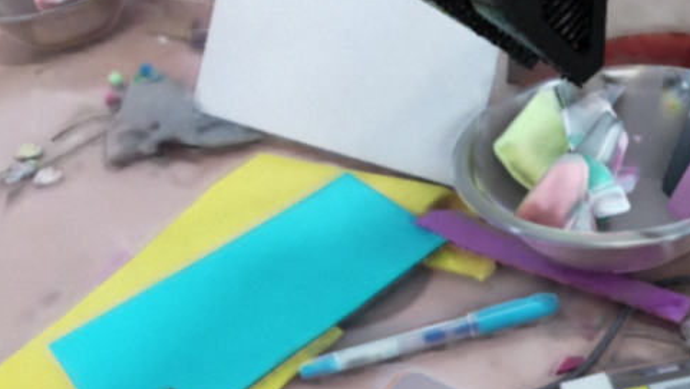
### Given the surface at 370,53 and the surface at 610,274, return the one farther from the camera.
The surface at 370,53

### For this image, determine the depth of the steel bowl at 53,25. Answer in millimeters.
Around 808 mm

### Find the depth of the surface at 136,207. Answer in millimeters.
Around 562 mm

